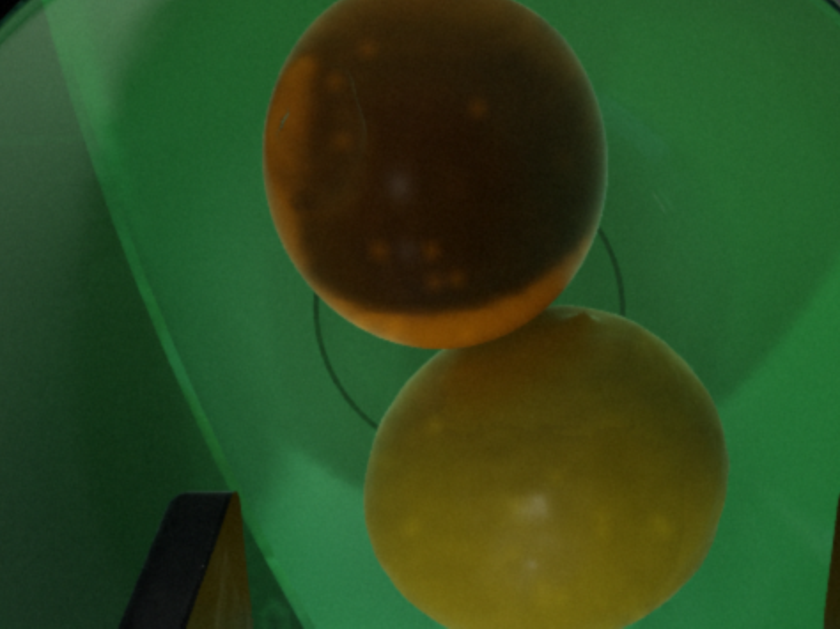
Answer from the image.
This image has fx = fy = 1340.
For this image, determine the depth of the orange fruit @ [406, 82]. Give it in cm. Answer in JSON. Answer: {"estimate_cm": 19.1}
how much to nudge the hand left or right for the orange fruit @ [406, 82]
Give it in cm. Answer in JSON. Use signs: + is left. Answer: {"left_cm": 1.8}
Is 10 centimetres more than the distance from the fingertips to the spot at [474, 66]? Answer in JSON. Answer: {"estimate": true}
